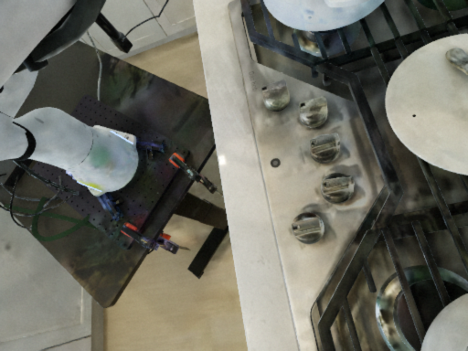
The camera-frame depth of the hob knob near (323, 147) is 15.9 inches.
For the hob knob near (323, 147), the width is 1.8 inches.
